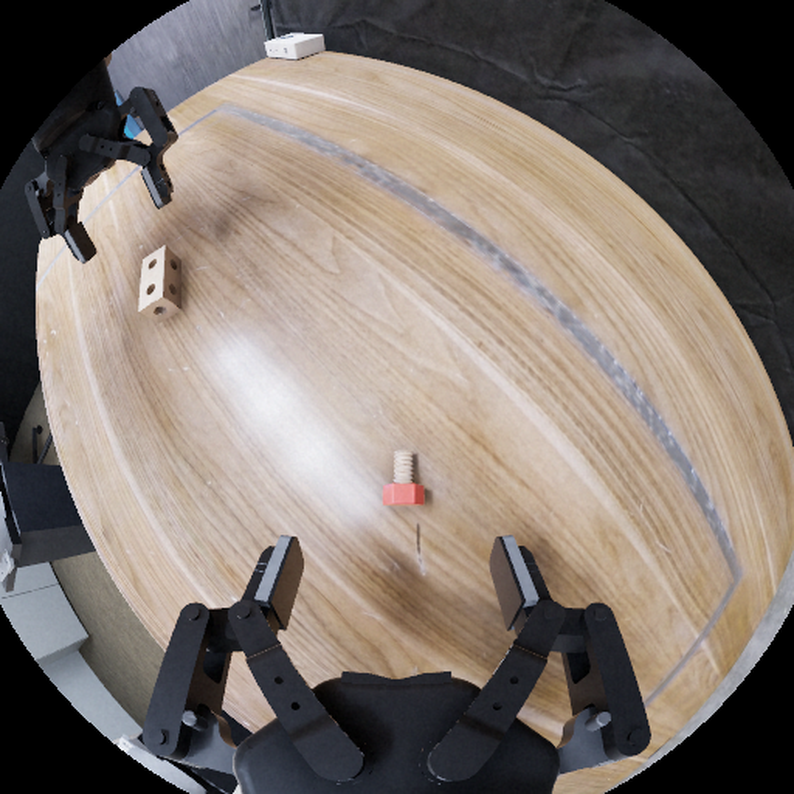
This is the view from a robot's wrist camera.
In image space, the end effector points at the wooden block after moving up.
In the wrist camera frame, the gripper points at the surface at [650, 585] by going down.
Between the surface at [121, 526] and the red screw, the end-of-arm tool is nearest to the red screw.
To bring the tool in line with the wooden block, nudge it left.
